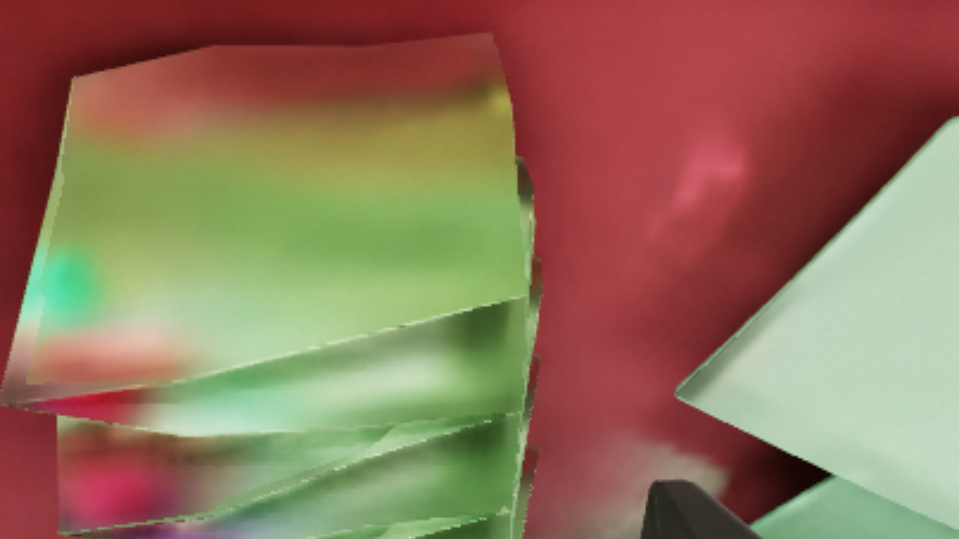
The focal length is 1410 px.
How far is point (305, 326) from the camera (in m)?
0.086
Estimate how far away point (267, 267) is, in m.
0.090
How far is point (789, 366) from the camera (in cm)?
11.3
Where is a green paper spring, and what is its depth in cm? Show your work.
Pixel: (271, 414)
Endpoints: (7, 365), (540, 365)
Apparent size = 540 - 7 = 533 px
True size ≈ 3.6 cm
Depth = focal length * true size / apparent size = 1410 * 3.6 / 533 = 9.5 cm
